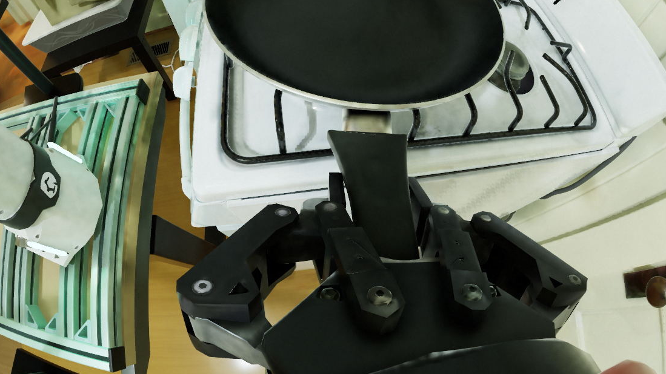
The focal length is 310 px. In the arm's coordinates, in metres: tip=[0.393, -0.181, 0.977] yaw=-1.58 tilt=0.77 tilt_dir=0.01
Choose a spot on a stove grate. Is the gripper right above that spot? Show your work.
Stove grate: pixel (412, 143)
Going straight down, the gripper lands at: (322, 277)
Gap right in the picture ≈ 0.054 m
Gap up in the picture ≈ 0.073 m
Picture right, in the arm's axes = (cos(yaw), sin(yaw)) = (cos(-1.58), sin(-1.58)) = (-0.009, -1.000)
Picture up, in the arm's axes = (-sin(yaw), cos(yaw)) = (1.000, -0.009)
Move = gap right × picture right + gap up × picture up = 0.054 × (-0.009, -1.000) + 0.073 × (1.000, -0.009) = (0.073, -0.055) m
Target = tip + move = (0.393, -0.181) + (0.073, -0.055) = (0.466, -0.236) m
Distance to move = √(0.073² + (-0.055)²) = 0.091 m
Lined up (within 0.02 m)? 0.091 ≥ 0.02, so no
